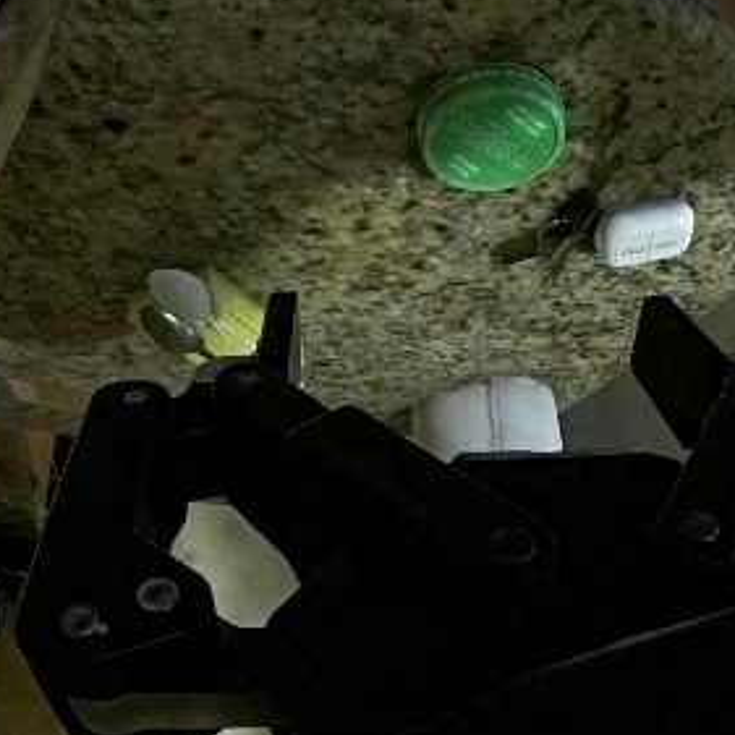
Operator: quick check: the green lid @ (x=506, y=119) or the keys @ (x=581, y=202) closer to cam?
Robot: The green lid
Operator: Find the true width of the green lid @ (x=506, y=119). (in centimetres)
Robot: 7 centimetres
